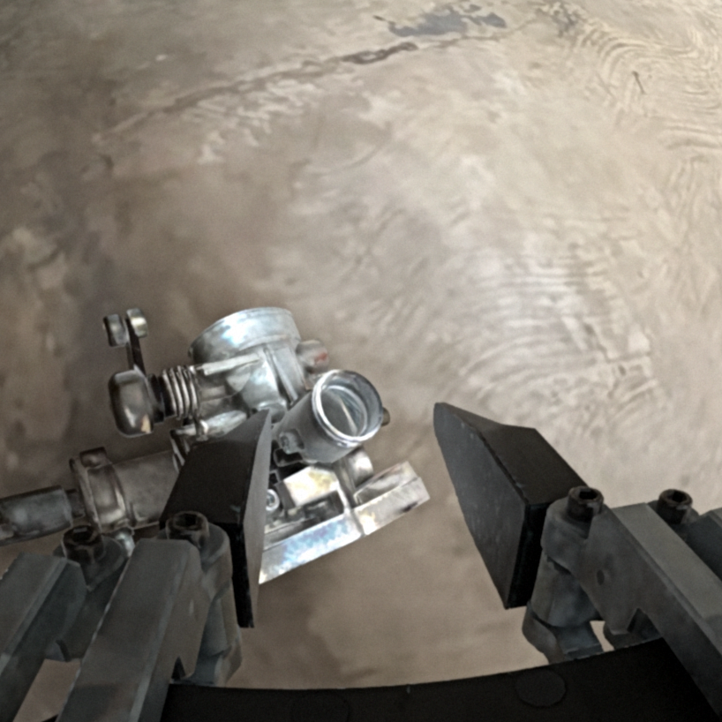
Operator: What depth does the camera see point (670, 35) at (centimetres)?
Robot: Roughly 40.1 cm from the viewpoint.
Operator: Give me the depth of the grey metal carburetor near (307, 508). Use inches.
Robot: Looks like 5.6 in.
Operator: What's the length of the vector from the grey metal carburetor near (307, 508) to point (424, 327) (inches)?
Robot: Just about 4.7 in.
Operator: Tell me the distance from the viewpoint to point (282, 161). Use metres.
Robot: Around 0.254 m.
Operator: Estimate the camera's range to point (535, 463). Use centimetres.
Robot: It's 8.8 cm away.
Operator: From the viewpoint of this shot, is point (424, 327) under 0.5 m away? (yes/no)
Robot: yes
